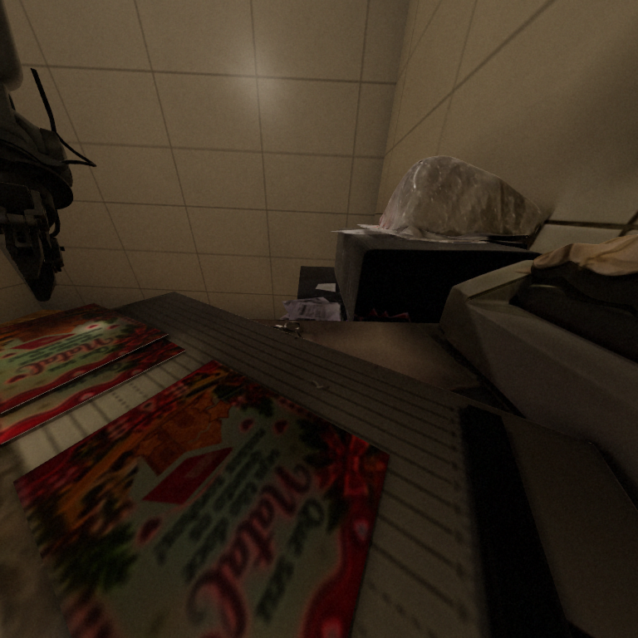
In terms of distance to the camera, which is greater: the cream cloth at (x=607, y=273) or the white sheets at (x=388, y=232)? Reply in plain English.
I think the white sheets.
In terms of distance to the camera, which is greater: the surface at (x=243, y=137) or the crumpled plastic wrapping at (x=437, y=208)? Reply in plain English.
I think the surface at (x=243, y=137).
In terms of distance to the camera, which is greater: the surface at (x=450, y=395) or the surface at (x=45, y=630)? Reply in plain English.
I think the surface at (x=450, y=395).
In terms of distance to the camera, which is greater: the surface at (x=55, y=322) or the surface at (x=636, y=212)? Reply in plain English.
I think the surface at (x=636, y=212).
How far into the scene is the surface at (x=359, y=528), counting from the camera? Reply in plain English.
The surface at (x=359, y=528) sits about 81 mm away.
Length of the straight line joining the surface at (x=45, y=630) and the surface at (x=243, y=137)? Reply in plain English.
Looks like 1805 mm.
What distance is there between the white sheets at (x=388, y=232) and the cream cloth at (x=607, y=273)? Reply in plain English.
About 264 mm apart.
